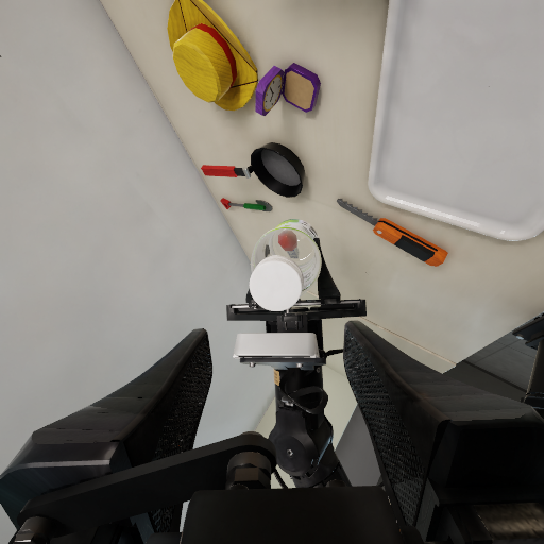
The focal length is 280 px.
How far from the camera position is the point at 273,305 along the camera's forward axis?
0.693 ft

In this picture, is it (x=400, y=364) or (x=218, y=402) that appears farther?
(x=218, y=402)

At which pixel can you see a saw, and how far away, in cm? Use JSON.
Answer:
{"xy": [424, 249], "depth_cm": 42.7}

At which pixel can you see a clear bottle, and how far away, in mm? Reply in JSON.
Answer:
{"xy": [302, 252], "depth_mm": 241}

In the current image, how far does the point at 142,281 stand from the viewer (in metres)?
0.67

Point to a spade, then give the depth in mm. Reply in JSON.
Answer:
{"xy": [226, 204], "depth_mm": 712}

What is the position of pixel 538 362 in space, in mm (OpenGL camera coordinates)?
(368, -126, -391)

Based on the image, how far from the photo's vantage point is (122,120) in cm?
49.7

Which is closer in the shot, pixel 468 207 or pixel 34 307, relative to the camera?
pixel 468 207

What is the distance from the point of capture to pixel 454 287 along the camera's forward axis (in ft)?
1.61

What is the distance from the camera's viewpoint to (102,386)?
2.300 feet

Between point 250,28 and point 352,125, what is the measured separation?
157mm

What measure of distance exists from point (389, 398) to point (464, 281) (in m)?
0.47

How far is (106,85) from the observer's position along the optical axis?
1.498 ft

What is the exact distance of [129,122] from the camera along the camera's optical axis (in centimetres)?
50.7

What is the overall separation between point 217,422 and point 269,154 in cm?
134.5

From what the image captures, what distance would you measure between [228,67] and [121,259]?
43.3cm

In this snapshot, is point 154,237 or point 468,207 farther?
point 154,237

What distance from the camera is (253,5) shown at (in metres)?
0.29

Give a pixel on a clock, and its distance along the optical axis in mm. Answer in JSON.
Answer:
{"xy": [293, 88], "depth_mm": 336}

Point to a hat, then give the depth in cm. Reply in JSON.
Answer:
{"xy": [210, 64], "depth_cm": 33.6}

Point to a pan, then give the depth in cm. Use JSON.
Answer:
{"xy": [275, 172], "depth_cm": 50.3}

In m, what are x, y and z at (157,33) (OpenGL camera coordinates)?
(-0.160, 0.335, -0.398)
